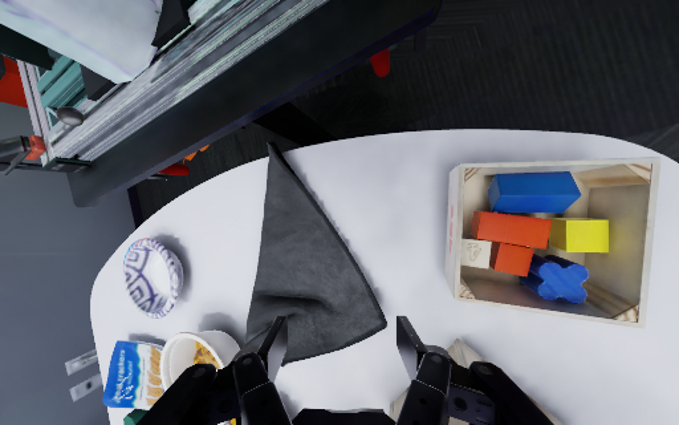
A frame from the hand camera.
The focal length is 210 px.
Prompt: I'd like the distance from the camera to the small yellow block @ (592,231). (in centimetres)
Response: 19.0

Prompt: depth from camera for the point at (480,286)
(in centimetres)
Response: 22.8

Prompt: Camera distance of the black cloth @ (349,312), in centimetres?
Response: 28.4

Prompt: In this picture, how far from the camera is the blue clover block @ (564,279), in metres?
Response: 0.191

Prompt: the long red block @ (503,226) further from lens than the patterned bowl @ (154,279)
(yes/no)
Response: No.

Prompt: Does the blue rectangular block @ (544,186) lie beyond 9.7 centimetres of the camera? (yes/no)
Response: Yes.

